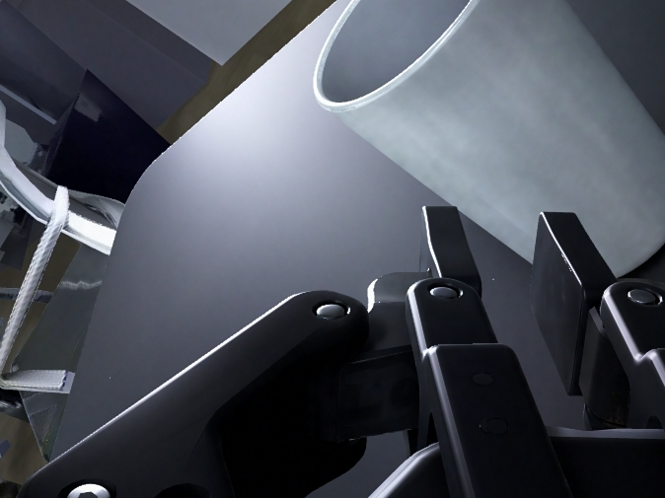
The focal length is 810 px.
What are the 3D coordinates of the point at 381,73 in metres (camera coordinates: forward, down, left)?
(0.306, -0.067, -0.019)

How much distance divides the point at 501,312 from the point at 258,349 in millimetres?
253

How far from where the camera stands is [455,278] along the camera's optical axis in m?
0.136

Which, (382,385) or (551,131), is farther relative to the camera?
(551,131)

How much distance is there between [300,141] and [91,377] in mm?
276

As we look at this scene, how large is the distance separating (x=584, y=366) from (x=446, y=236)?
0.035 m

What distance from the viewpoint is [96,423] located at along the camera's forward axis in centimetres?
63.0

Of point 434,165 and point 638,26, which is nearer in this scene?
point 434,165

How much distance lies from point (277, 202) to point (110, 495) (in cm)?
48.1

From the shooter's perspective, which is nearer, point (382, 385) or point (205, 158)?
point (382, 385)

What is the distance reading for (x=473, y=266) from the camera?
0.140 m

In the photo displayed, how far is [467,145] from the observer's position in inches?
9.95

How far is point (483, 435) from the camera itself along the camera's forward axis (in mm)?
89

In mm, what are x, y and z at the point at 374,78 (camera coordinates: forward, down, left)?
(304, -65, -16)

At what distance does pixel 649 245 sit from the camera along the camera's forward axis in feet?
0.954

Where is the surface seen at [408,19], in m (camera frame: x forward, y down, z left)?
(0.306, -0.088, -0.029)

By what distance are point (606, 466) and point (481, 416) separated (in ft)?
0.054

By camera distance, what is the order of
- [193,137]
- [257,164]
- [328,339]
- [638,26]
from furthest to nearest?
[193,137] → [257,164] → [638,26] → [328,339]

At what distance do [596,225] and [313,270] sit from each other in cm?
23.2

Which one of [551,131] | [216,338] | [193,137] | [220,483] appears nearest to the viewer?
[220,483]

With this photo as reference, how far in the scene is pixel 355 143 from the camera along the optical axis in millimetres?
517

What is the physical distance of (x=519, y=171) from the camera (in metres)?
0.261

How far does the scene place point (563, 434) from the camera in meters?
0.101
